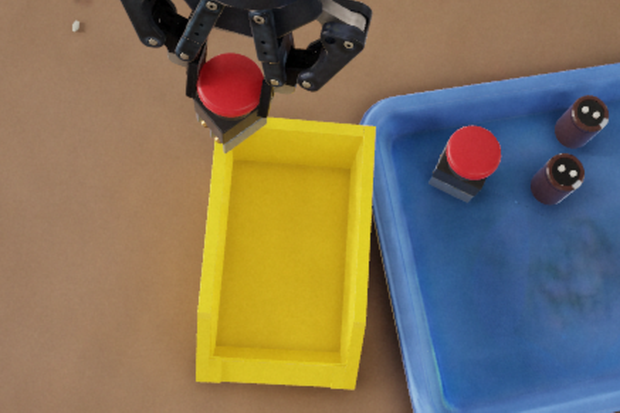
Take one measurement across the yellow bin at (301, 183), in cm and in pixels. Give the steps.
Real span ≈ 18.6 cm
Edges: (278, 384), (292, 119)
Span in pixels = √((292 - 278)² + (384 - 119)²) = 265 px
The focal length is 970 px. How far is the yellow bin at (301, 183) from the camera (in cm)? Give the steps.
Distance = focal length · real span / span in pixels = 970 · 18.6 / 265 = 68.1 cm
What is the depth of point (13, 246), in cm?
70.7
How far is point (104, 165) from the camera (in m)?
0.734
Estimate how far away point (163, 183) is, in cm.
73.6
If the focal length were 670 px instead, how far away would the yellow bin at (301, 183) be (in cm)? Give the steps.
Distance = focal length · real span / span in pixels = 670 · 18.6 / 265 = 47.0 cm
